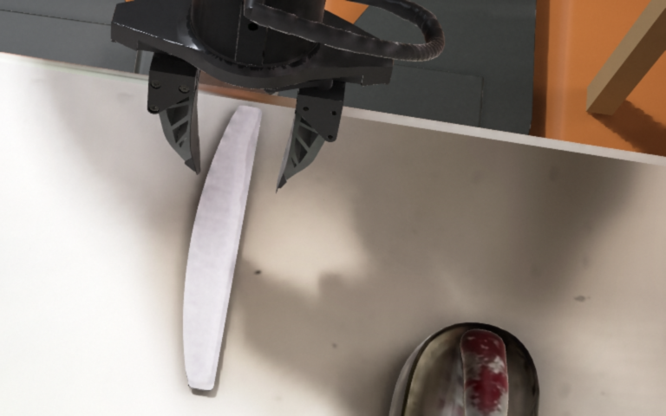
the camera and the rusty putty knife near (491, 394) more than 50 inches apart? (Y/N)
N.

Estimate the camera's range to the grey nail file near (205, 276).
34.7 inches.

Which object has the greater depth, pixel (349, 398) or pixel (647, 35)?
Pixel (647, 35).

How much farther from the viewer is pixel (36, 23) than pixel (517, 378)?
37.9 inches.

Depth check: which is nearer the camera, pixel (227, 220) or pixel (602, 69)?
Pixel (227, 220).

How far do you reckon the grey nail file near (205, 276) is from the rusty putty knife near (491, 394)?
7.6 inches.

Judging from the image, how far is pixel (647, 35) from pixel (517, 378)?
36.6 inches.

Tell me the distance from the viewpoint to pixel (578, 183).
36.6 inches.

